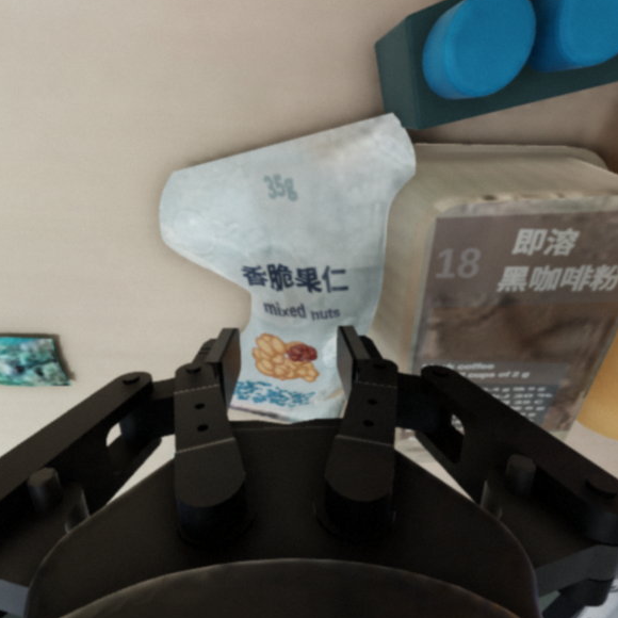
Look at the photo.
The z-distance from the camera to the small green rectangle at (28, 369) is 20.3cm.
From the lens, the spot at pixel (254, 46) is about 14.0cm away.
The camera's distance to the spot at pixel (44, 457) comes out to 7.5cm.
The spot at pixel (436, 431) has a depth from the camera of 11.2cm.
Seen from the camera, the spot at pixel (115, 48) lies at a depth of 13.8cm.
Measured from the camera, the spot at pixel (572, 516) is 6.8cm away.
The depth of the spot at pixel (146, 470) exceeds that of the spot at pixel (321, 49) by 12.8cm.
